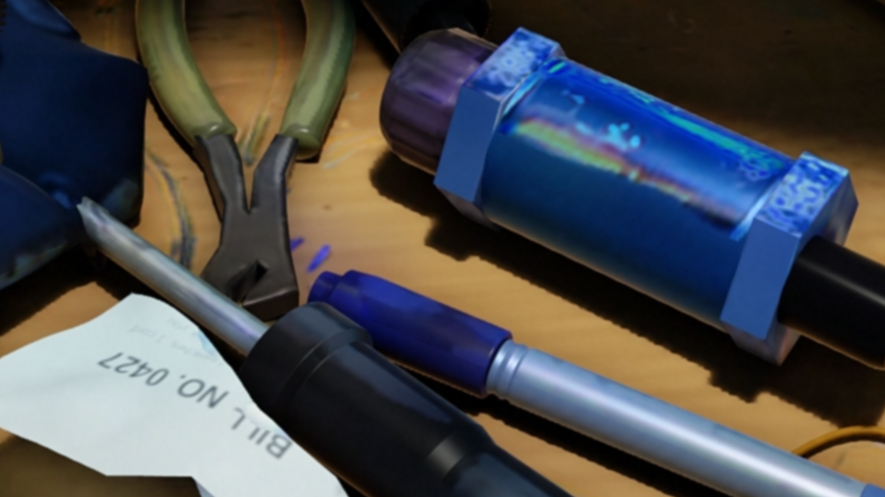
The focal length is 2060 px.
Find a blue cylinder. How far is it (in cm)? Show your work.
Location: (628, 157)
Opposite edges: (614, 279), (693, 113)
Span in the image = √((693 − 614)² + (279 − 113)²) = 184 px
Real span ≈ 3.3 cm
Distance from the camera = focal length × real span / span in the image = 2060 × 3.3 / 184 = 36.9 cm
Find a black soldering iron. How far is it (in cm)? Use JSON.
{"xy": [407, 440], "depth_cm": 33.0}
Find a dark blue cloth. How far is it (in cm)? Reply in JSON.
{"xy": [64, 151], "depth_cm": 38.2}
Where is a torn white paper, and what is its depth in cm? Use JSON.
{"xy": [144, 399], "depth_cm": 32.9}
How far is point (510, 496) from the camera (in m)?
0.321
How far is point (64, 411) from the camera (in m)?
0.325
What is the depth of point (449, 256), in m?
0.387
